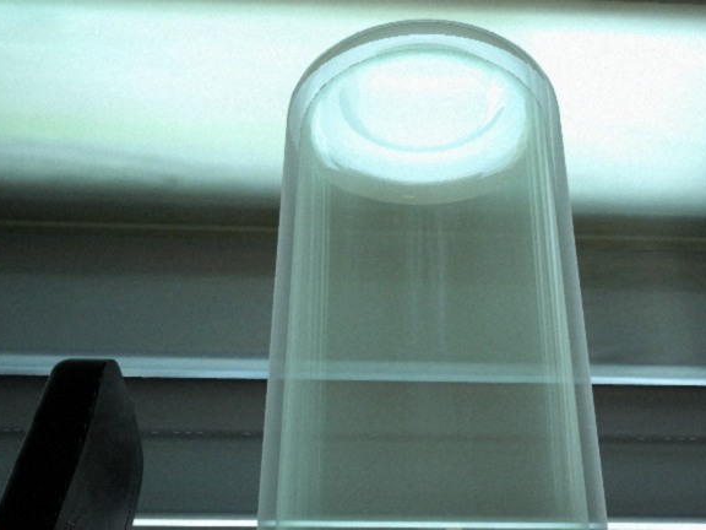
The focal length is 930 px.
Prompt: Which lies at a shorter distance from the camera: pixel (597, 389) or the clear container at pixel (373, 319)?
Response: clear container at pixel (373, 319)

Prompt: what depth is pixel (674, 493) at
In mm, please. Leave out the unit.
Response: 175

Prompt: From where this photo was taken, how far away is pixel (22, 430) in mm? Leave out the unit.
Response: 181

